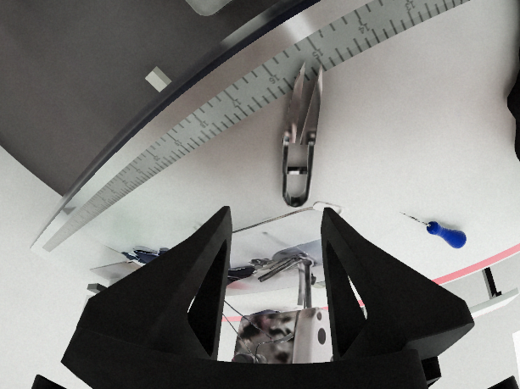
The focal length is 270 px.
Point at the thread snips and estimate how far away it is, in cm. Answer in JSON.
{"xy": [289, 128], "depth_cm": 14.6}
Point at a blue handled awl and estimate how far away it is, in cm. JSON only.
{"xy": [457, 240], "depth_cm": 22.6}
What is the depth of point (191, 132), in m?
0.155
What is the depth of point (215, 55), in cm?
13.1
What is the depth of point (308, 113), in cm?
13.9
